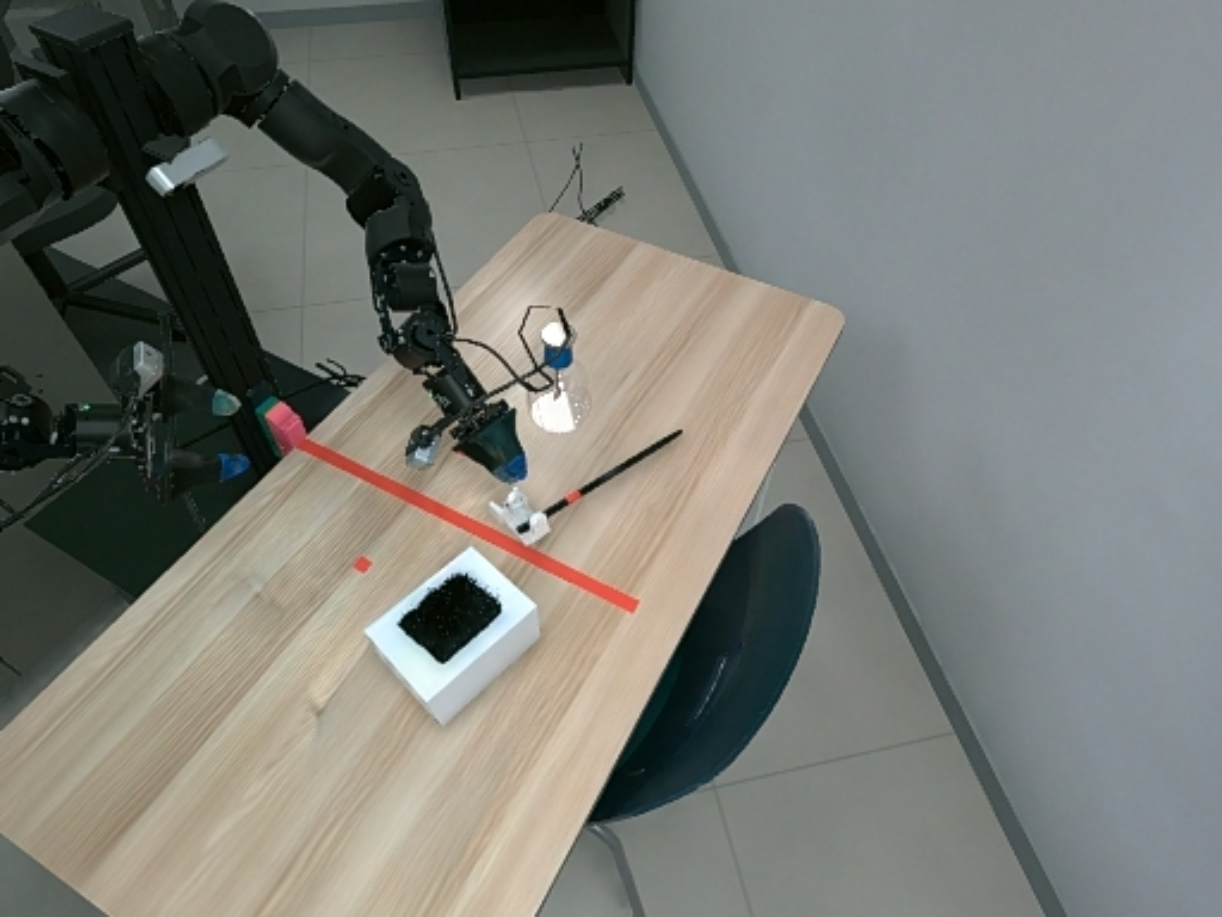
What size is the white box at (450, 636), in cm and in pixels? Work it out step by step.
Real span ≈ 15.7 cm
Edges: (401, 680), (511, 582)
Apparent span = √((511 − 401)² + (680 − 582)²) = 147 px
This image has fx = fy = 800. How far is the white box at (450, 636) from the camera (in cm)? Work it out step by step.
Distance from the camera = focal length × real span ÷ apparent span = 800 × 15.7 ÷ 147 = 85.4 cm
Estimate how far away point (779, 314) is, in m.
1.326
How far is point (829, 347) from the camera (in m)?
1.278
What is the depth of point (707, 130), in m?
2.538
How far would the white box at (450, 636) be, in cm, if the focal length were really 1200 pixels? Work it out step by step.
Distance from the camera = focal length × real span ÷ apparent span = 1200 × 15.7 ÷ 147 = 128.2 cm
